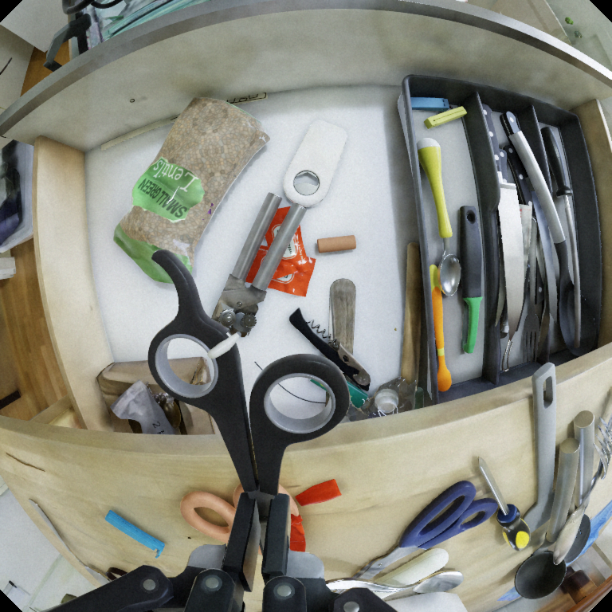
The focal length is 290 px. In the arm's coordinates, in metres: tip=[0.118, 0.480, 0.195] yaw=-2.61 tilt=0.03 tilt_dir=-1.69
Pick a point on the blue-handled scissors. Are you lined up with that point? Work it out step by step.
Blue-handled scissors: at (455, 516)
Going straight down, the gripper lands at: (288, 337)
Gap right in the image ≈ 0.133 m
Gap up in the image ≈ -0.092 m
Image right, in the arm's axes = (cos(yaw), sin(yaw)) = (cos(-2.61), sin(-2.61)) = (-0.862, -0.507)
Image up, in the arm's axes = (-sin(yaw), cos(yaw)) = (0.507, -0.862)
Move = gap right · image right + gap up · image up = 0.133 · (-0.862, -0.507) + (-0.092) · (0.507, -0.862) = (-0.161, 0.012) m
Target = tip + move = (0.118, 0.480) + (-0.161, 0.012) = (-0.043, 0.492) m
Distance to move = √((-0.161)² + 0.012²) = 0.161 m
Lined up (within 0.02 m)? 0.161 ≥ 0.02, so no
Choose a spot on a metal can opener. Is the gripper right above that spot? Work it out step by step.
Metal can opener: at (238, 309)
Going straight down, the gripper lands at: (288, 337)
Gap right in the image ≈ -0.057 m
Gap up in the image ≈ 0.036 m
Image right, in the arm's axes = (cos(yaw), sin(yaw)) = (cos(-2.61), sin(-2.61)) = (-0.862, -0.507)
Image up, in the arm's axes = (-sin(yaw), cos(yaw)) = (0.507, -0.862)
Move = gap right · image right + gap up · image up = -0.057 · (-0.862, -0.507) + 0.036 · (0.507, -0.862) = (0.067, -0.002) m
Target = tip + move = (0.118, 0.480) + (0.067, -0.002) = (0.185, 0.478) m
Distance to move = √(0.067² + (-0.002)²) = 0.067 m
Lined up (within 0.02 m)? 0.067 ≥ 0.02, so no
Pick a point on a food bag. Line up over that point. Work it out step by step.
Food bag: at (190, 151)
Going straight down, the gripper lands at: (288, 337)
Gap right in the image ≈ -0.097 m
Gap up in the image ≈ 0.204 m
Image right, in the arm's axes = (cos(yaw), sin(yaw)) = (cos(-2.61), sin(-2.61)) = (-0.862, -0.507)
Image up, in the arm's axes = (-sin(yaw), cos(yaw)) = (0.507, -0.862)
Move = gap right · image right + gap up · image up = -0.097 · (-0.862, -0.507) + 0.204 · (0.507, -0.862) = (0.187, -0.127) m
Target = tip + move = (0.118, 0.480) + (0.187, -0.127) = (0.305, 0.353) m
Distance to move = √(0.187² + (-0.127)²) = 0.226 m
Lined up already (within 0.02 m)? 0.226 ≥ 0.02, so no
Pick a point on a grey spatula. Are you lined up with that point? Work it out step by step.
Grey spatula: at (544, 506)
Going straight down, the gripper lands at: (288, 337)
Gap right in the image ≈ 0.264 m
Gap up in the image ≈ -0.138 m
Image right, in the arm's axes = (cos(yaw), sin(yaw)) = (cos(-2.61), sin(-2.61)) = (-0.862, -0.507)
Image up, in the arm's axes = (-sin(yaw), cos(yaw)) = (0.507, -0.862)
Move = gap right · image right + gap up · image up = 0.264 · (-0.862, -0.507) + (-0.138) · (0.507, -0.862) = (-0.298, -0.015) m
Target = tip + move = (0.118, 0.480) + (-0.298, -0.015) = (-0.180, 0.465) m
Distance to move = √((-0.298)² + (-0.015)²) = 0.298 m
Lined up (within 0.02 m)? 0.298 ≥ 0.02, so no
